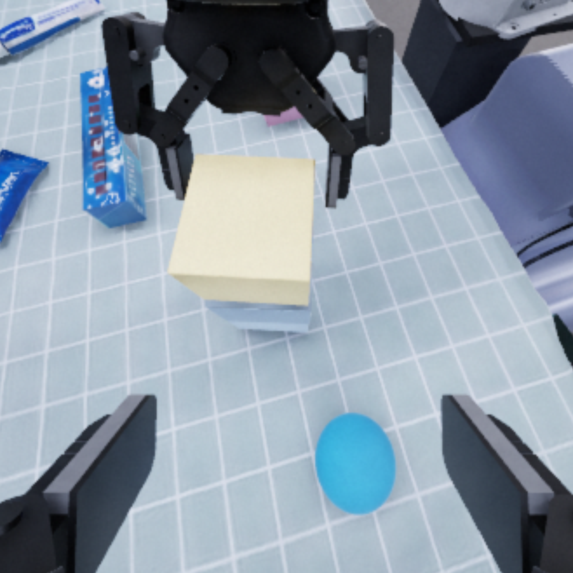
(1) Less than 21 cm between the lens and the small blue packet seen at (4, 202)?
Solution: No.
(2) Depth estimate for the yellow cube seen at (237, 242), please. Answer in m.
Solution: Roughly 0.178 m.
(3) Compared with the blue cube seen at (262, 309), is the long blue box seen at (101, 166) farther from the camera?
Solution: Yes.
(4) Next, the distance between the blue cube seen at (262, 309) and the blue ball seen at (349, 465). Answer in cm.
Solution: Roughly 13.8 cm.
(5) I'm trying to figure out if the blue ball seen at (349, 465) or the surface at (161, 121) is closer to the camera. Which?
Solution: The surface at (161, 121).
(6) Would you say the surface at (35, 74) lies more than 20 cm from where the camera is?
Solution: Yes.
